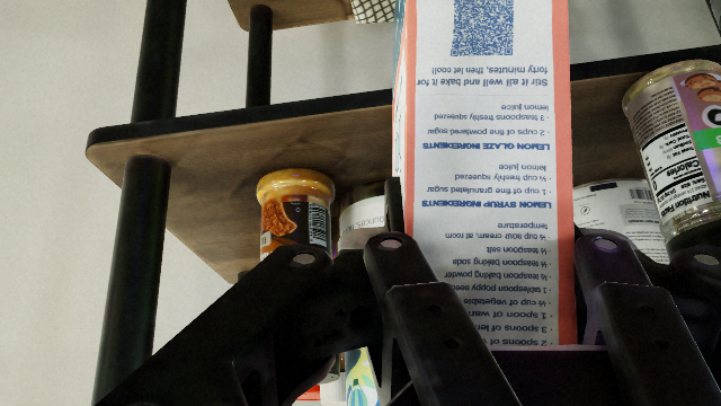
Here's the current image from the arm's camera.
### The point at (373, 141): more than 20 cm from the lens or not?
yes

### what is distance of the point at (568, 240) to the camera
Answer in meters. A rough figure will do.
0.13 m

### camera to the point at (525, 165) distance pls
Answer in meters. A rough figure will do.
0.13 m

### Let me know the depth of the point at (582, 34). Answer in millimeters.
818 mm

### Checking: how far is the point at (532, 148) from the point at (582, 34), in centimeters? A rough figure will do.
77 cm

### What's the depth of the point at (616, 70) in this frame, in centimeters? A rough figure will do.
33 cm

